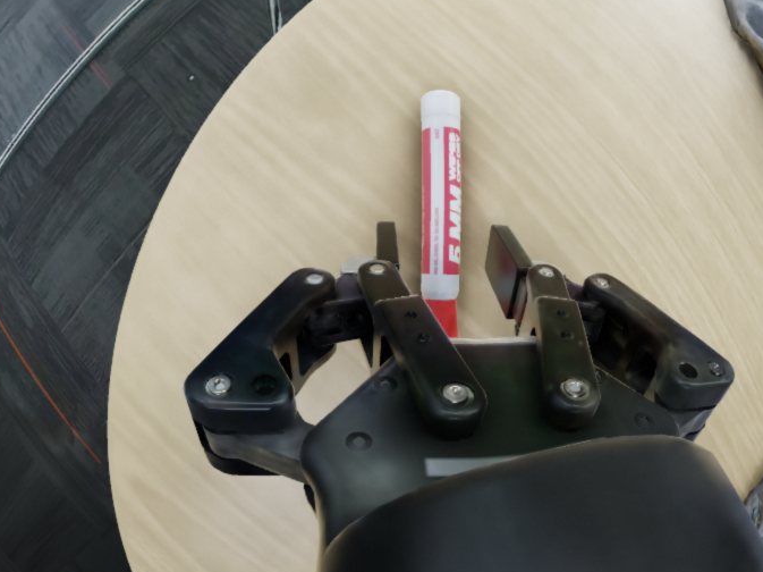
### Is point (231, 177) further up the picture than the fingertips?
Yes.

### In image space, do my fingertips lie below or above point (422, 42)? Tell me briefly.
The fingertips appear below point (422, 42) in the photo.

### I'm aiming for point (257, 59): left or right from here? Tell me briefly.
Point (257, 59) lies to the gripper's left.

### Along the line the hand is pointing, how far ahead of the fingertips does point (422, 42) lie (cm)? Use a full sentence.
Only counting the approach direction, point (422, 42) is forward of the fingertip plane by 7.0 cm.

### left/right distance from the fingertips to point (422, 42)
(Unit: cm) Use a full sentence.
The lateral move that lines the hand up with point (422, 42) is 0.3 cm to the left.

